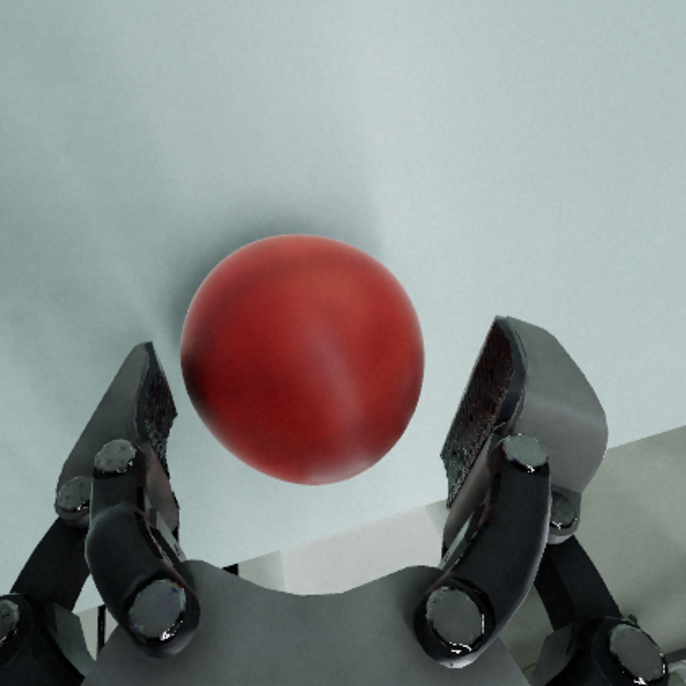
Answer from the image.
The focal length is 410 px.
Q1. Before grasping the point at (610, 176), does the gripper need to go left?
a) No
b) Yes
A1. a

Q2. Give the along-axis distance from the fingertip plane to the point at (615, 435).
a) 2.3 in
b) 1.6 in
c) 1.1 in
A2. b

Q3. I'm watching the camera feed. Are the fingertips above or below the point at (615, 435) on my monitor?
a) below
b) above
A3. b

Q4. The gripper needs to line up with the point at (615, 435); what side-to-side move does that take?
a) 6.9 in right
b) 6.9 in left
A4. a

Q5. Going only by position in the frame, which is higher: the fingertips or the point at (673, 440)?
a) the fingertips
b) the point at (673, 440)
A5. a

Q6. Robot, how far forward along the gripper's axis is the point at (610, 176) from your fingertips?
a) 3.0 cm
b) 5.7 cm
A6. b

